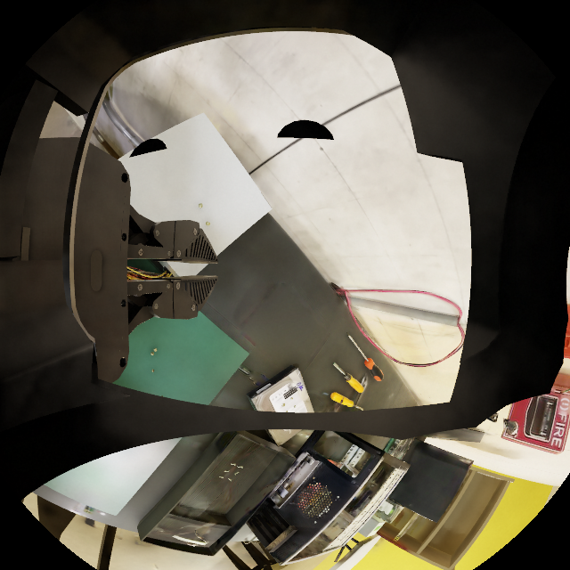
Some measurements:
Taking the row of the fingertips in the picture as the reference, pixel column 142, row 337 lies below it.
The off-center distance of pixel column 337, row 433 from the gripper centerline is 16.9 cm to the right.
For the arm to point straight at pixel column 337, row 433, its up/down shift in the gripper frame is 34.3 cm down.
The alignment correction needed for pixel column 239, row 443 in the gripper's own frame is 1.6 cm to the left and 29.9 cm down.
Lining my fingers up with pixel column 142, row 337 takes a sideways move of 11.5 cm to the left.
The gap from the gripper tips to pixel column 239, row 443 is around 32.1 cm.
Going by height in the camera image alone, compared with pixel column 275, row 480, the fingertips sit higher.
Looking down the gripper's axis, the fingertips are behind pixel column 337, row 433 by 21.3 cm.
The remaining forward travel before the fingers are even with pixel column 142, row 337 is 3.9 cm.
